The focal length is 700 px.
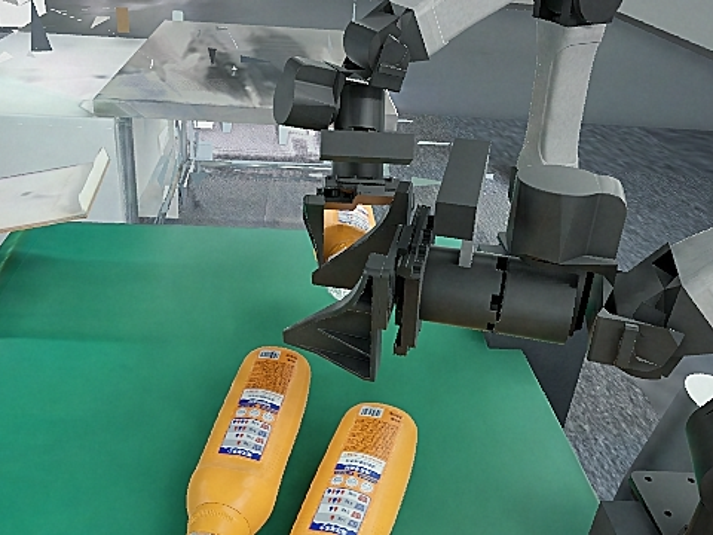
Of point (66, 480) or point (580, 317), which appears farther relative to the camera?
point (66, 480)

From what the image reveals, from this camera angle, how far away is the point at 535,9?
0.84 meters

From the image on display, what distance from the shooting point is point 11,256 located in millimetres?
1094

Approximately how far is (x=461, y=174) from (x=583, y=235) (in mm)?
87

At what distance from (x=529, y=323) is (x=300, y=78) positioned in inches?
14.47

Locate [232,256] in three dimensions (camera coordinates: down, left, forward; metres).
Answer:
(-0.019, 0.207, 1.160)

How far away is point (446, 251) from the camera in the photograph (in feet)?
1.67

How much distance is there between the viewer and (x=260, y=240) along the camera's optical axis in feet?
4.01

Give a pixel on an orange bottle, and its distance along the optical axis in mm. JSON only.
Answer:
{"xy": [358, 459], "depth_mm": 678}

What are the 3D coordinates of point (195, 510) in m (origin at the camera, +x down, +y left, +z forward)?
(0.219, 0.145, 0.625)

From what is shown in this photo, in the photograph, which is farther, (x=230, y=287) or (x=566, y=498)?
(x=230, y=287)

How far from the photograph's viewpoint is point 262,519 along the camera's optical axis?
2.115 ft

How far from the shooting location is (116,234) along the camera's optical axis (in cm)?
119.3

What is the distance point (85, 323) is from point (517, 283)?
2.221ft

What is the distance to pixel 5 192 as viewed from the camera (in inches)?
39.96

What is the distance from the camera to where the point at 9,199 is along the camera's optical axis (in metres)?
0.99

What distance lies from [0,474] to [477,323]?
0.53 metres

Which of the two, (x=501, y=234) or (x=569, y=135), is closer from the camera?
(x=569, y=135)
